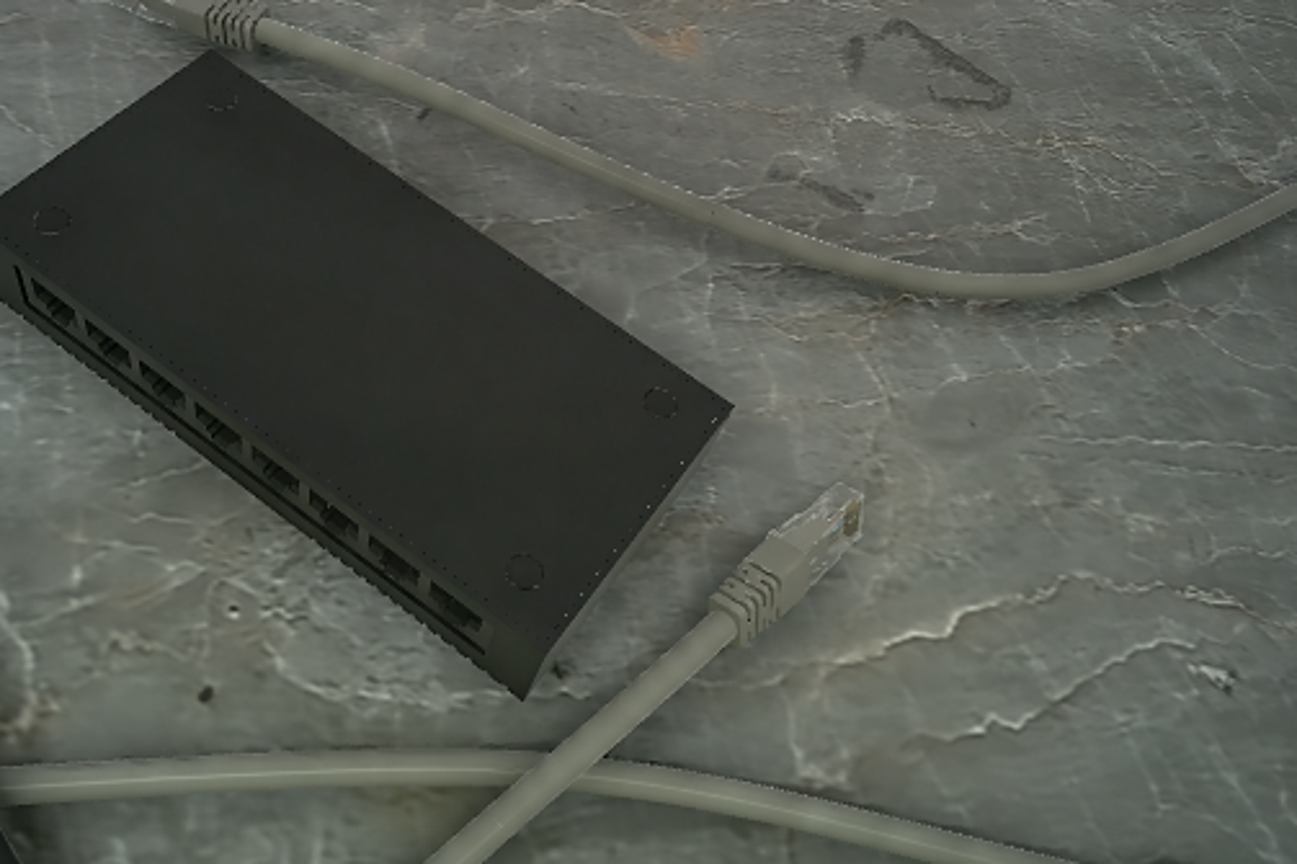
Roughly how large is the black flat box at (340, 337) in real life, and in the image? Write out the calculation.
Actual size ~ 14.1 cm
Edge pixels: (79, 142), (632, 556)
Size in the image = sqrt((632 - 79)**2 + (556 - 142)**2) = 691 px
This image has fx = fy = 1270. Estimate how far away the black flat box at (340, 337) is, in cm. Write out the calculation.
Depth = focal length * actual size / size in the image = 1270 * 14.1 / 691 = 25.9 cm
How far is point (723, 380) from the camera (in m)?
0.290
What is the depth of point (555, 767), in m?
0.221
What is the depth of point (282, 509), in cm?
24.8
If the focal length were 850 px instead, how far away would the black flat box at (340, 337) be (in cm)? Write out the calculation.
Depth = focal length * actual size / size in the image = 850 * 14.1 / 691 = 17.3 cm
